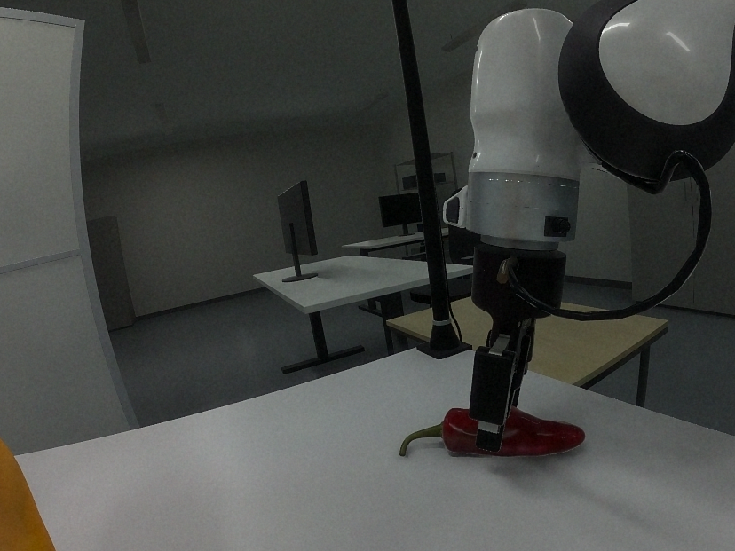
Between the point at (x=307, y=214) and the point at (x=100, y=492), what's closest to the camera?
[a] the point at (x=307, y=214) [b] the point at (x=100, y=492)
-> b
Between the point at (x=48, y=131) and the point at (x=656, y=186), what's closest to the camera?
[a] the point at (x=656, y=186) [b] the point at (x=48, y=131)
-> a
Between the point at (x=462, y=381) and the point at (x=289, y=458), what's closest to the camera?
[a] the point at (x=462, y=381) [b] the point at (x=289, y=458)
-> b
